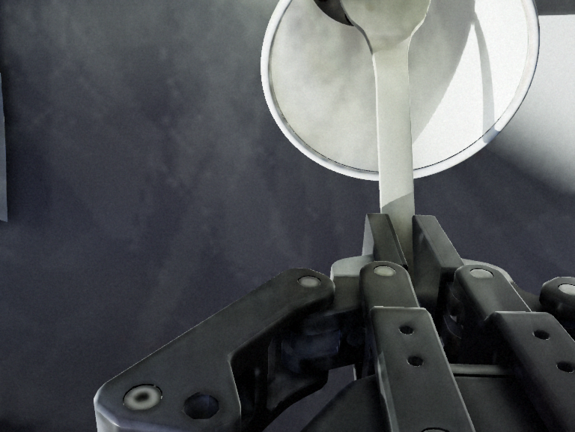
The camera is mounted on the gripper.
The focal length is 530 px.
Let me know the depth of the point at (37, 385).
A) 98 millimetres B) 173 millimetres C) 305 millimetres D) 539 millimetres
D) 539 millimetres
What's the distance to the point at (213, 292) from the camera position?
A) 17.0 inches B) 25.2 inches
A) 17.0 inches
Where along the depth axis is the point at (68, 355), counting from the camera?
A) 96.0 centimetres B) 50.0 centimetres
B) 50.0 centimetres
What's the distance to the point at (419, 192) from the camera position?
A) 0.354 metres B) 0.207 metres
A) 0.354 metres
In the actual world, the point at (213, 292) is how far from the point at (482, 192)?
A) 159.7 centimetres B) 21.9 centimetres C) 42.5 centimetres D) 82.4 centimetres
B) 21.9 centimetres
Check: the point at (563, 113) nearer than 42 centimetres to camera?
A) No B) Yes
B) Yes
